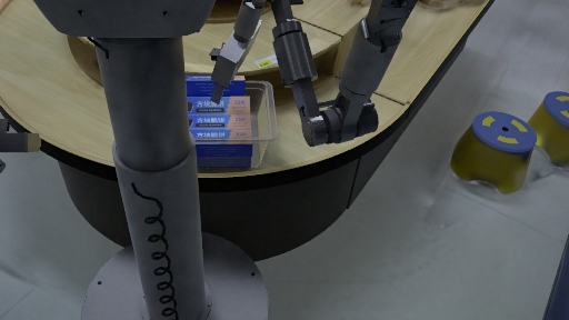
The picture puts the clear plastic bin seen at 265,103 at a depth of 1.42 m.
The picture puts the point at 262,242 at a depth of 1.80 m.
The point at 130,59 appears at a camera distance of 0.78 m.
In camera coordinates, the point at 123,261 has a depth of 1.51 m.
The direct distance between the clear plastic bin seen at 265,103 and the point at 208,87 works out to 0.16 m.
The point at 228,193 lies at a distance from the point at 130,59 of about 0.83 m.
